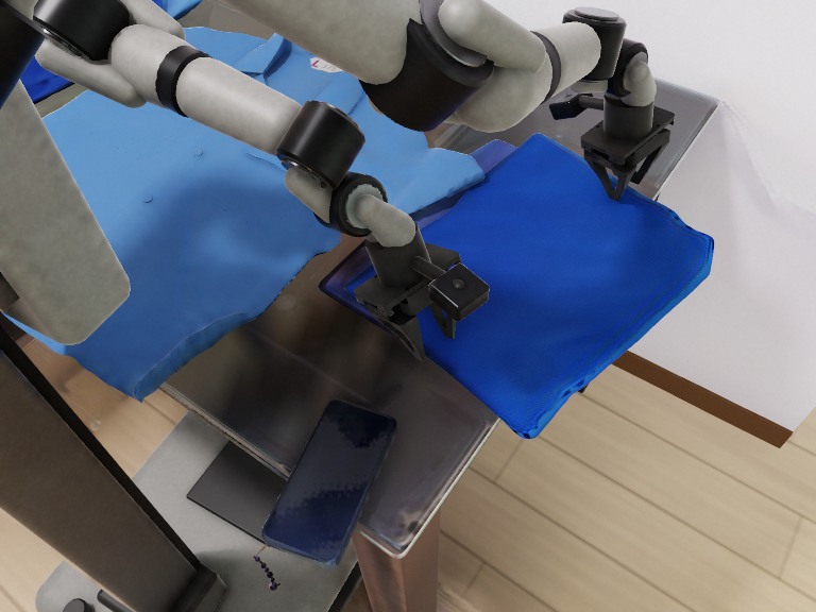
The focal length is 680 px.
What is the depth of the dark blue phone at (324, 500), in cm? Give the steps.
Physical size ≈ 8.4 cm
Edge pixels: (285, 483), (361, 516)
Apparent size = √((361 - 285)² + (516 - 483)²) = 83 px
Depth = focal length × physical size / apparent size = 680 × 8.4 / 83 = 68.8 cm
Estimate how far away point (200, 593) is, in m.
1.11
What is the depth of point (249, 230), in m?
0.93
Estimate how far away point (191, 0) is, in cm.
130.3
